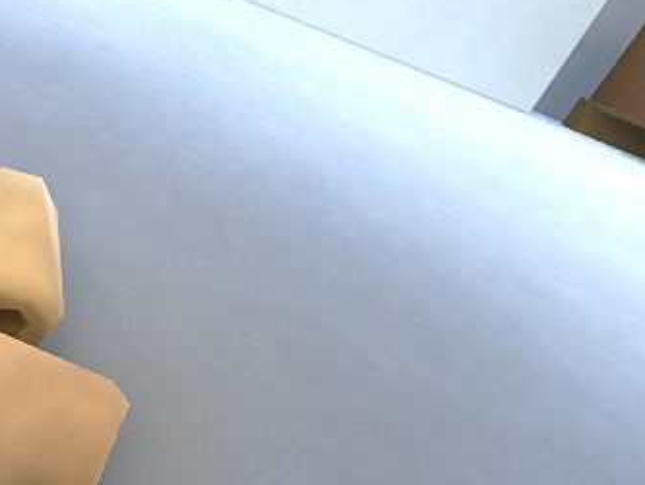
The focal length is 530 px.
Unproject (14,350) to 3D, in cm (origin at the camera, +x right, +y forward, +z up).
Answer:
(-3.4, 5.3, -1.2)

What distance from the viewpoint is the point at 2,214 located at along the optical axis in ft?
0.26

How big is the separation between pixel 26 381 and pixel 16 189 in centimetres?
5.0

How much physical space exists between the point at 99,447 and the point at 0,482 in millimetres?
10

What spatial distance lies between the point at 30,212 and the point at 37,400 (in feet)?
0.15

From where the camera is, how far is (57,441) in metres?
0.05

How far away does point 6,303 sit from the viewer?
67 mm

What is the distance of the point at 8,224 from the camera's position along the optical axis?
0.08 metres

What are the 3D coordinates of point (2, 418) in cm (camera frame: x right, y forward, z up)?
(-3.2, 4.7, -1.8)

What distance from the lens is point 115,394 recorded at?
0.06 m

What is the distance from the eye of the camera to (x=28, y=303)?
0.07 metres

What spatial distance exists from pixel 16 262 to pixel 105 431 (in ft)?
0.11

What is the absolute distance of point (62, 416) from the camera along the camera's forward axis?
50 mm

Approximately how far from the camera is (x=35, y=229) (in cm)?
8.0

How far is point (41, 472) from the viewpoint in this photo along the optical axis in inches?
1.82

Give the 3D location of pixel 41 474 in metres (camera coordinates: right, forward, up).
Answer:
(-0.027, 0.046, -0.023)
